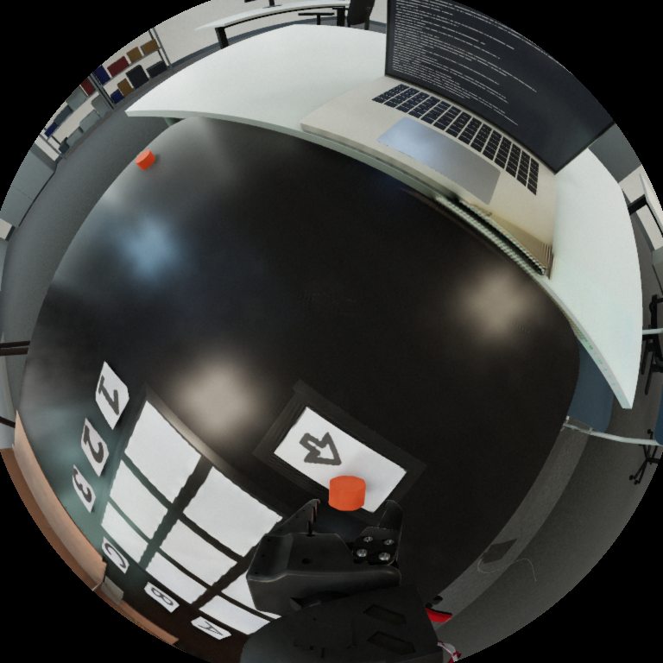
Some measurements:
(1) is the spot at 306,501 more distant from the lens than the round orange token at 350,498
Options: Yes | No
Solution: Yes
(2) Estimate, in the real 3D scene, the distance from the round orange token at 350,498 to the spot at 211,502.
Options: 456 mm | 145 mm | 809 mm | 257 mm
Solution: 145 mm
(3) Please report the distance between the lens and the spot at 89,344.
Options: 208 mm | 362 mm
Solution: 208 mm
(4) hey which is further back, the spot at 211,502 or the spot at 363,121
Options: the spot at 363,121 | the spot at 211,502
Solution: the spot at 363,121
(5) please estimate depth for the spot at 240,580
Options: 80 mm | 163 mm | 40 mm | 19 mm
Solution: 163 mm
